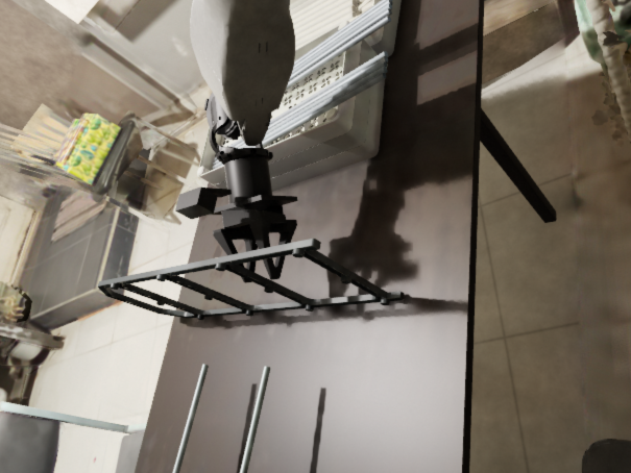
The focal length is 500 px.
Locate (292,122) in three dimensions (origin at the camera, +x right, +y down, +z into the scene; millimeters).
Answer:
(-34, -169, 751)

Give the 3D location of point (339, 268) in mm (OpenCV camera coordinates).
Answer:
(27, 36, 557)

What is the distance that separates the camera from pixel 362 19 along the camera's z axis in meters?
0.715

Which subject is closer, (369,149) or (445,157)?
(445,157)

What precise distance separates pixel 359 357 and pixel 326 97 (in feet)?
1.178

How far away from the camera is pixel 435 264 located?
23.97 inches

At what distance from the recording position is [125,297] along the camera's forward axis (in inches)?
33.40

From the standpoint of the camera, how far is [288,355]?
705 millimetres

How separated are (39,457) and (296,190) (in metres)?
1.134

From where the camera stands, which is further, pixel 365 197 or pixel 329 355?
pixel 365 197

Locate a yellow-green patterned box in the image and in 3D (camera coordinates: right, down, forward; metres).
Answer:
(81, 163), at (-1.052, -0.329, 2.263)

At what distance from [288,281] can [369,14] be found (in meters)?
0.401

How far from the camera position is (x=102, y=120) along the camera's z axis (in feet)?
7.526

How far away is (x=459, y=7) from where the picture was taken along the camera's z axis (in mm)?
765

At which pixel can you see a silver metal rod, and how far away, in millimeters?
(374, 20), 692 millimeters

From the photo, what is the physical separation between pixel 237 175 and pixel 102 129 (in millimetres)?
1930

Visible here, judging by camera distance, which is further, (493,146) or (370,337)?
(493,146)

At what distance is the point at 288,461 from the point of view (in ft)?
2.072

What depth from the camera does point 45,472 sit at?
4.459 feet
